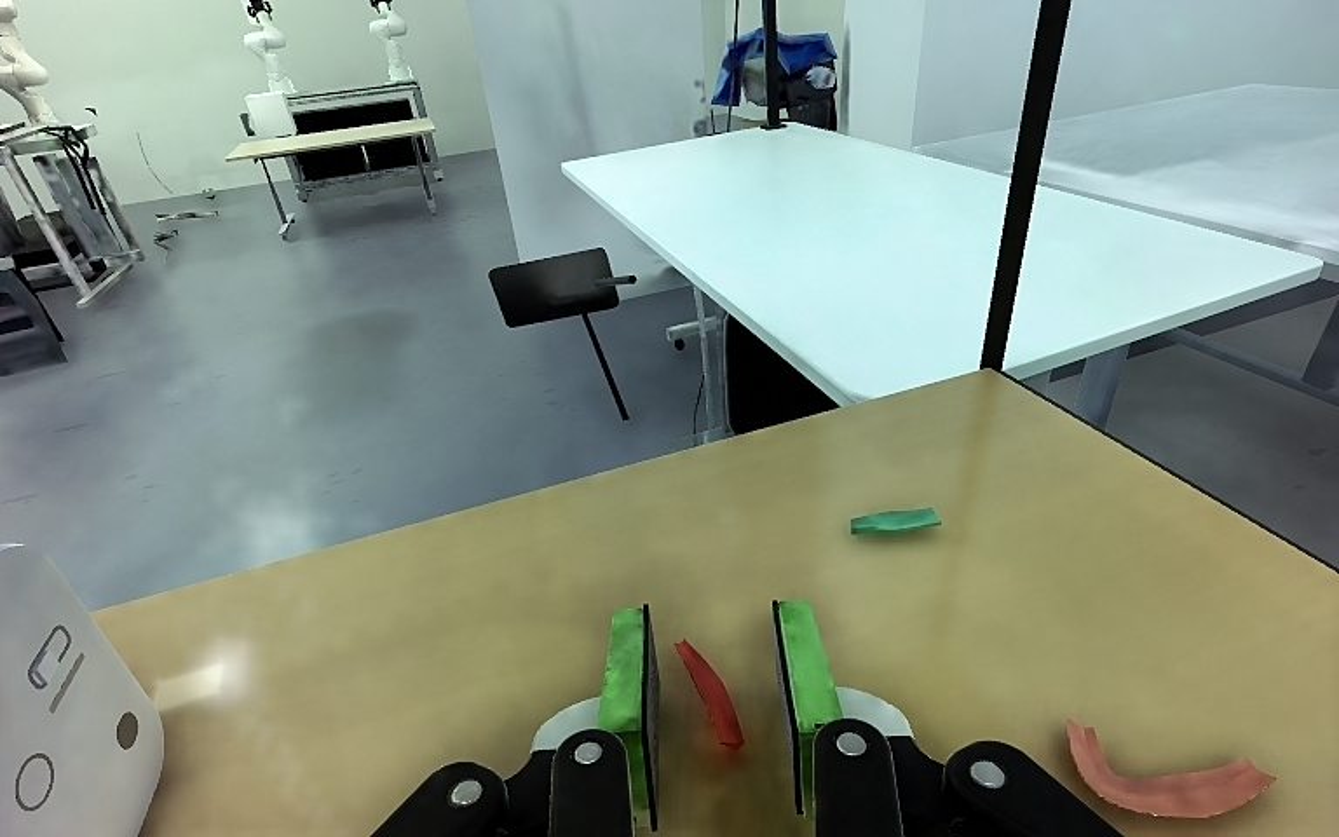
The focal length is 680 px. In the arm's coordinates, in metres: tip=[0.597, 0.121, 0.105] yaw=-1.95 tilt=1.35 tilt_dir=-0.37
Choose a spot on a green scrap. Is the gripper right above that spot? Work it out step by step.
Green scrap: at (884, 520)
Spot straight below the gripper: (717, 677)
Gap right in the image ~ 0.050 m
Gap up in the image ~ 0.048 m
Image right, in the arm's axes = (cos(yaw), sin(yaw)) = (cos(-1.95), sin(-1.95)) = (-0.370, -0.929)
Image up, in the arm's axes = (-sin(yaw), cos(yaw)) = (0.929, -0.370)
Move = gap right * image right + gap up * image up = 0.050 * (-0.370, -0.929) + 0.048 * (0.929, -0.370) = (0.026, -0.064) m
Target = tip + move = (0.597, 0.121) + (0.026, -0.064) = (0.623, 0.057) m
Distance to move = sqrt(0.026**2 + (-0.064)**2) = 0.069 m
Lined up (within 0.02 m)? 0.069 >= 0.02, so no
